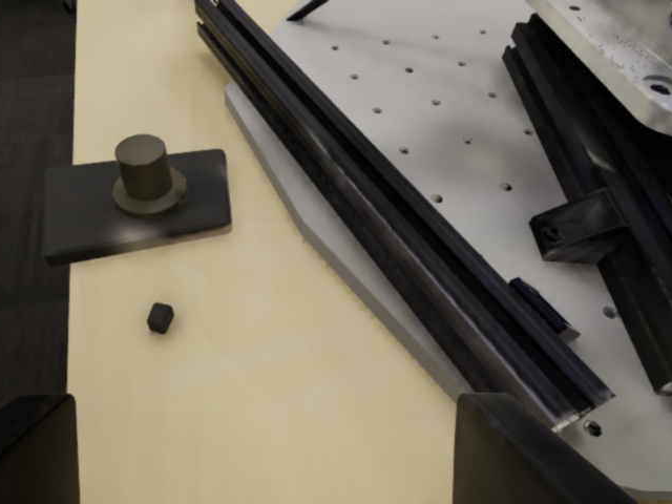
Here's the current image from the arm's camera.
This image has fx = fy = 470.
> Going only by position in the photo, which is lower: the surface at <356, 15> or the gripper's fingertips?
The gripper's fingertips are lower in the photo.
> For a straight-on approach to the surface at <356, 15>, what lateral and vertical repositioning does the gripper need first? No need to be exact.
To point right at the surface at <356, 15>, I need to shift 7 centimetres to the right and 19 centimetres up.
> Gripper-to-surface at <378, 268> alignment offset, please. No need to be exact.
The in-plane displacement between the gripper axis and the surface at <378, 268> amounts to 5 centimetres to the right and 1 centimetre up.
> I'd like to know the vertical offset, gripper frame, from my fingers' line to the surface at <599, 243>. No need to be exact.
In the tool frame, the surface at <599, 243>'s up/down displacement from the approach line is 2 centimetres up.
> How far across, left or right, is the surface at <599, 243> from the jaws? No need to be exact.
I need to move sideways to line up with the surface at <599, 243>, and the move is 14 centimetres to the right.
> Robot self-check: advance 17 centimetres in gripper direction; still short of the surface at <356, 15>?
yes
